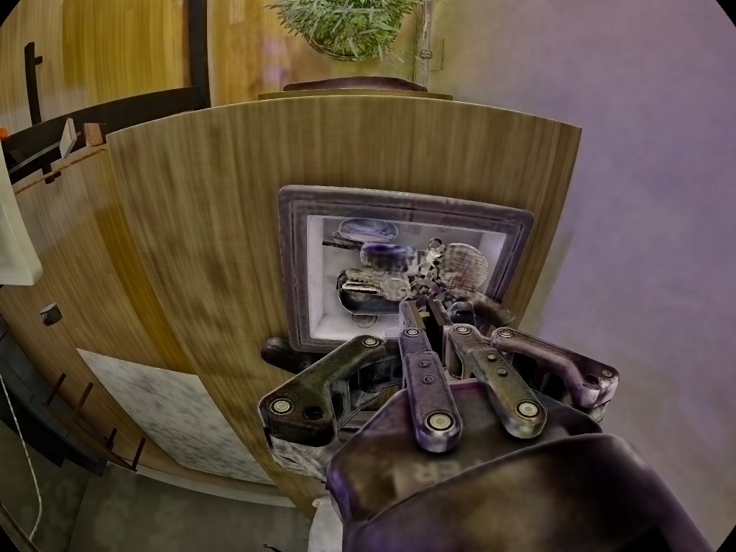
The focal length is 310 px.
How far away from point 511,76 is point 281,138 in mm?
256

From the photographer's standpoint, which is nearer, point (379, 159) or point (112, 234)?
point (379, 159)

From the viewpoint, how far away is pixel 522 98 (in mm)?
240

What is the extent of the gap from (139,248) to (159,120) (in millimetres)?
116

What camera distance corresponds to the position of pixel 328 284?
0.235 m

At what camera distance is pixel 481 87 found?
0.337 meters

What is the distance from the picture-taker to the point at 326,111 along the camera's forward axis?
165 mm

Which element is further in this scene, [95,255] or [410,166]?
[95,255]

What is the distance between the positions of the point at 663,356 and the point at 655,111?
0.131 metres

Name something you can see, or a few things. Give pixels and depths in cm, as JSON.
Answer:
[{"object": "small oval disc", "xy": [387, 232], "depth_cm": 17.8}, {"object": "small potted plant", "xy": [356, 39], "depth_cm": 44.5}]

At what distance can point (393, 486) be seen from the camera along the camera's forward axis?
0.058 m

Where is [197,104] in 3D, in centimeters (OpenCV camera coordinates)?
(-48.4, -48.6, 68.0)

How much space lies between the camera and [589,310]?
0.565 ft

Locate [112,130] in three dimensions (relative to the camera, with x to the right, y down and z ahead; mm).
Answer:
(-480, -273, 386)

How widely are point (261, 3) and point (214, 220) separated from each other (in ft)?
2.835

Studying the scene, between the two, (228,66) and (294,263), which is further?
(228,66)

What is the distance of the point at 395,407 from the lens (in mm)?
86

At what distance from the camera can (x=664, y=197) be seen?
102mm
